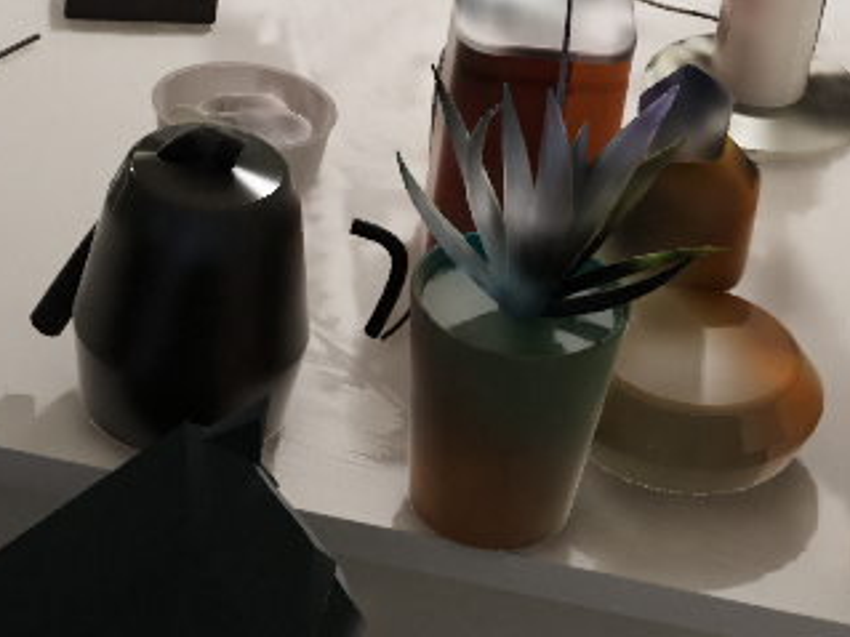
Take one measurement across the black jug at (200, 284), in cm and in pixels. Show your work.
True size: about 19.0 cm
Endpoints: (43, 296), (306, 277)
Size in the image = sqrt((306 - 43)^2 + (296 - 277)^2) = 264 px
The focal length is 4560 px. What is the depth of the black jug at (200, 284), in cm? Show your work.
Distance from the camera = focal length * true size / size in the image = 4560 * 19.0 / 264 = 328.2 cm
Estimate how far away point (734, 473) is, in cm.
309.8
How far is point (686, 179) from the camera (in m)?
3.189
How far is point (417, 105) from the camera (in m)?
3.538
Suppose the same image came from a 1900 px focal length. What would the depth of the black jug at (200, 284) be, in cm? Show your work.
Distance from the camera = focal length * true size / size in the image = 1900 * 19.0 / 264 = 136.7 cm
